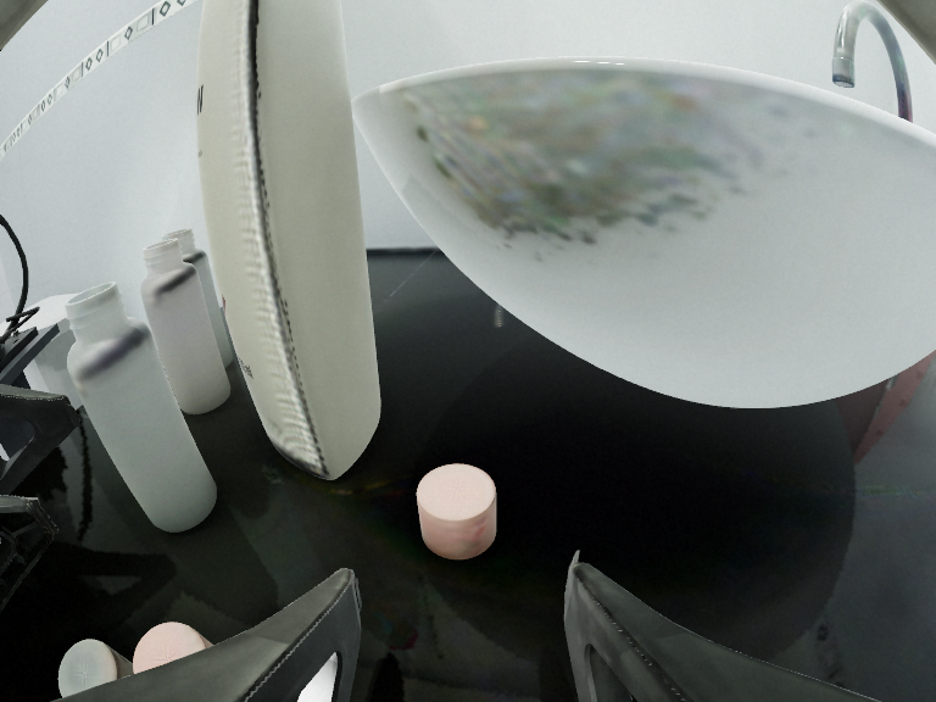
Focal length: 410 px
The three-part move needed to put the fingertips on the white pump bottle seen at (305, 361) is 5cm to the left, 4cm up and 5cm forward.
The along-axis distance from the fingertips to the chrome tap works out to 12cm.
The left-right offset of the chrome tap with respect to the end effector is 26cm to the right.
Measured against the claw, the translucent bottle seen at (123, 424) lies left.
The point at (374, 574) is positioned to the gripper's left.
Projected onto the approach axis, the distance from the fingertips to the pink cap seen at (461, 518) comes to 3cm.
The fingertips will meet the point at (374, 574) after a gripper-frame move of 3cm to the left, 2cm down and 3cm forward.
